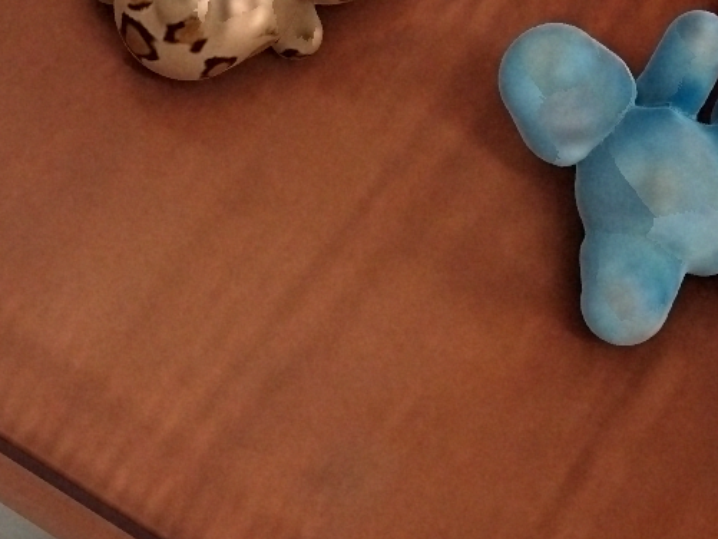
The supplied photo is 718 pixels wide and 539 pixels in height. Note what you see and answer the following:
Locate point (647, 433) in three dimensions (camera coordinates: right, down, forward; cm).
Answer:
(5.3, 3.0, 31.8)

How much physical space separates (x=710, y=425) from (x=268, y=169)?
0.097 m

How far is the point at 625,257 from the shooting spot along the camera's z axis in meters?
0.310

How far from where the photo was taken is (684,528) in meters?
0.310

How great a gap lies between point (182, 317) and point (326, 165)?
0.043m

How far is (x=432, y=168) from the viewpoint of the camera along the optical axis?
1.112ft

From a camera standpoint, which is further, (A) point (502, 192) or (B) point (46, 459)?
(A) point (502, 192)

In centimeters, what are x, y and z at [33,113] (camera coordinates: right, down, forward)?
(-6.3, -3.0, 33.6)

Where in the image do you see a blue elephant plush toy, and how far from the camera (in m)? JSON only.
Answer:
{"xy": [672, 169], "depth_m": 0.307}

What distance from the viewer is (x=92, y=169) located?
332 mm

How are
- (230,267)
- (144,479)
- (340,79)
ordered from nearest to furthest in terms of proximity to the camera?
(144,479)
(230,267)
(340,79)

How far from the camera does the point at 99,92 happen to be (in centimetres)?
34.0

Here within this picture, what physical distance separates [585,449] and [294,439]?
53 millimetres

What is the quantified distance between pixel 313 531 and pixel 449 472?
0.027 metres

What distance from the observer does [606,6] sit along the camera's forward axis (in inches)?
14.20

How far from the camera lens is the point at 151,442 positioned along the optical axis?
30.8cm

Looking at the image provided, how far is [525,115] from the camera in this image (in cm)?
31.2

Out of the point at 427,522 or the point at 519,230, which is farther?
the point at 519,230
